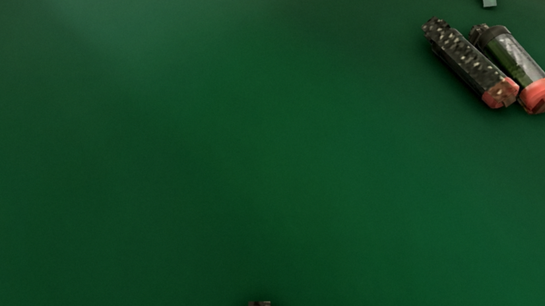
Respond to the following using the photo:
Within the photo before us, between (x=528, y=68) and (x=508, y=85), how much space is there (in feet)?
0.075

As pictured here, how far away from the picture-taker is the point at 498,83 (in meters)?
0.215

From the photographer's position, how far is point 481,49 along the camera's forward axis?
0.249 m

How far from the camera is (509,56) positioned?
23.0cm

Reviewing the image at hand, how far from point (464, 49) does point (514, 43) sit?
3.2 cm

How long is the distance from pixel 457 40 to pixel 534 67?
4.2 cm

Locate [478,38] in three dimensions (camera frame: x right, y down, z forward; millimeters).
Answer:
(128, -71, 247)

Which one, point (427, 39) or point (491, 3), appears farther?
point (491, 3)

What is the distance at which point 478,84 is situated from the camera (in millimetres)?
221

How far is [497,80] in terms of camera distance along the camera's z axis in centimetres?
21.6

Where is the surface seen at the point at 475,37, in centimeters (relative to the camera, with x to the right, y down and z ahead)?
(12.8, -7.3, 25.1)

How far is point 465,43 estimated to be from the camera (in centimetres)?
22.8

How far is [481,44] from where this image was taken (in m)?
0.245

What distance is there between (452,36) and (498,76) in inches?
1.42

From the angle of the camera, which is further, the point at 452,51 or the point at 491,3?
the point at 491,3

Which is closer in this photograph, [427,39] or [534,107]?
[534,107]

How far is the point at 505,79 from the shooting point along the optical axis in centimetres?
21.4
